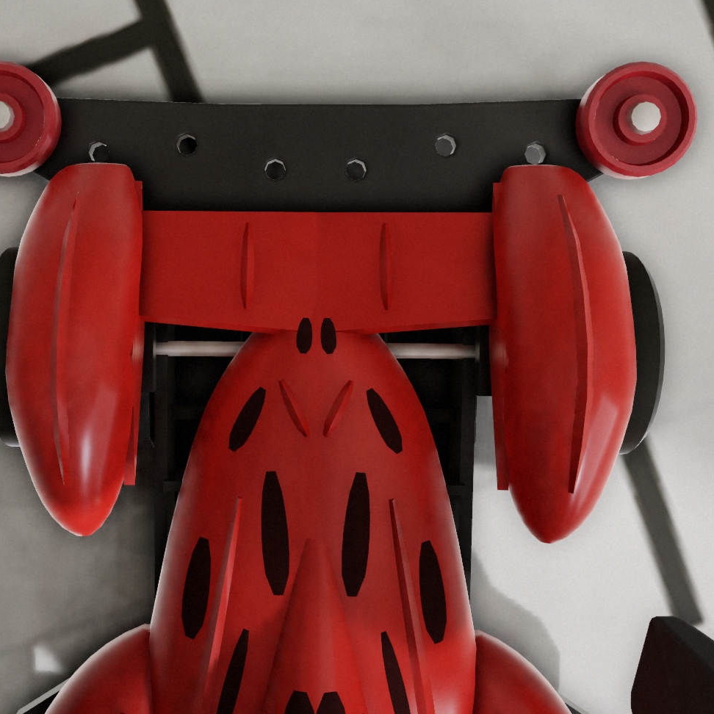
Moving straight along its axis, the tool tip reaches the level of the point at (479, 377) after 1.6 cm.
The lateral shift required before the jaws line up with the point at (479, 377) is 2.3 cm to the right.
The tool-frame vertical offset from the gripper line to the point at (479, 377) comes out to 2.8 cm up.
